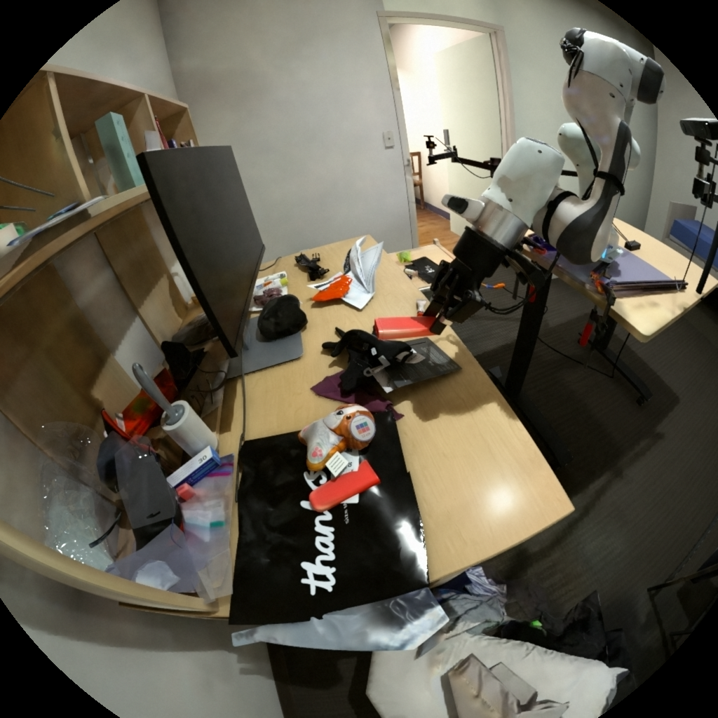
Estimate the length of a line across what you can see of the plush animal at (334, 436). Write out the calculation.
Real span: about 12.7 cm
Edge pixels: (306, 464), (364, 408)
Span in pixels = sqrt((364 - 306)^2 + (464 - 408)^2) = 81 px
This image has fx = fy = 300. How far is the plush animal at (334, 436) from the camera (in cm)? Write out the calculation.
Distance from the camera = focal length * real span / span in pixels = 300 * 12.7 / 81 = 47.0 cm
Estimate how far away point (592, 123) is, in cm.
23.7
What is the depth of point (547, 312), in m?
1.811
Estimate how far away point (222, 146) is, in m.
0.553
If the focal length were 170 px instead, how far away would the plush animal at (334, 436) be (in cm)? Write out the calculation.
Distance from the camera = focal length * real span / span in pixels = 170 * 12.7 / 81 = 26.7 cm
